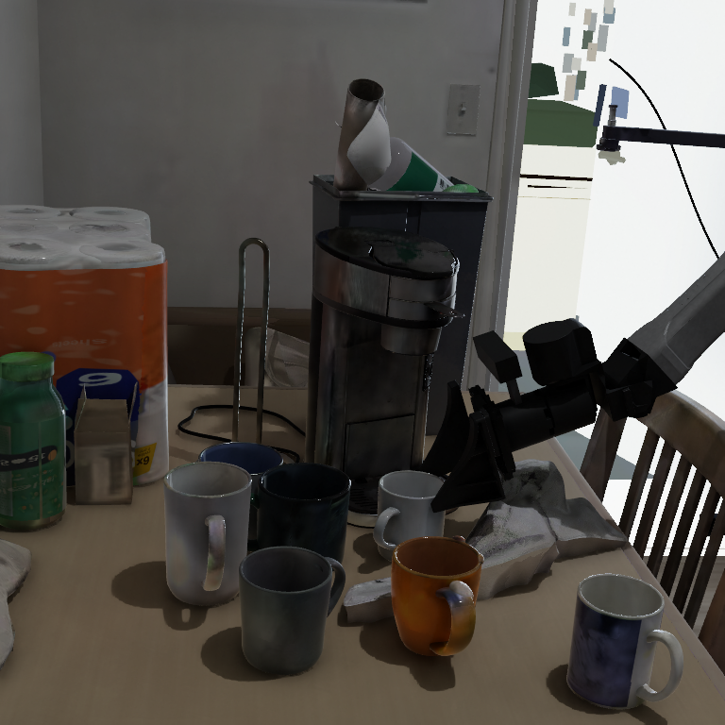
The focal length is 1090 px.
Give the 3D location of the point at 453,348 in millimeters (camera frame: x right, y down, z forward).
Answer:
(129, -19, 1545)

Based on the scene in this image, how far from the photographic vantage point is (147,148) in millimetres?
2353

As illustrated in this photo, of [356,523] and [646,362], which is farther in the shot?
[356,523]

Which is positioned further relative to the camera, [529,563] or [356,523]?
[356,523]

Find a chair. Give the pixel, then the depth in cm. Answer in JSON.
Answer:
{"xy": [680, 423], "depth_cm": 147.3}

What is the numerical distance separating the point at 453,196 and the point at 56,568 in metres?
0.697

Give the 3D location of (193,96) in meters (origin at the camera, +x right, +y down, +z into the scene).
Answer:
(-0.363, -0.569, 2.329)

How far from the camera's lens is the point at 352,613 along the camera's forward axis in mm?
1090

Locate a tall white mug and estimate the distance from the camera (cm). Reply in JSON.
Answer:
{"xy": [210, 531], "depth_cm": 104.5}

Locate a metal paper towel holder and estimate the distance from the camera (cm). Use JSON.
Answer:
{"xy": [261, 345], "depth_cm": 137.1}

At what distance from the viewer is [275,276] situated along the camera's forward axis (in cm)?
247.1

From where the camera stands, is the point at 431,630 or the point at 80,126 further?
the point at 80,126

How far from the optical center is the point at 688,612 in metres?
1.375

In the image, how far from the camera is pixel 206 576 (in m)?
1.056

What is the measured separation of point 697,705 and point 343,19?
1.713m

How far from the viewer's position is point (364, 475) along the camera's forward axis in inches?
54.34

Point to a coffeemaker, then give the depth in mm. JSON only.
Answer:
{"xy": [384, 295], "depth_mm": 1232}

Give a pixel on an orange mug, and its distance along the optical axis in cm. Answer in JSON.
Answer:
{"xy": [432, 593], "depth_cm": 101.0}

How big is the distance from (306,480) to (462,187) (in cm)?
48.3

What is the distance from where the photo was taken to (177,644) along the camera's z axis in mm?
1041

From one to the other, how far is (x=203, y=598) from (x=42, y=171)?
4.901 ft

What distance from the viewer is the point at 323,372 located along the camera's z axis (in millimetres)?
1319

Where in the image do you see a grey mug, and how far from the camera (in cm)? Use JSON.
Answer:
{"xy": [297, 606], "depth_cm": 97.6}
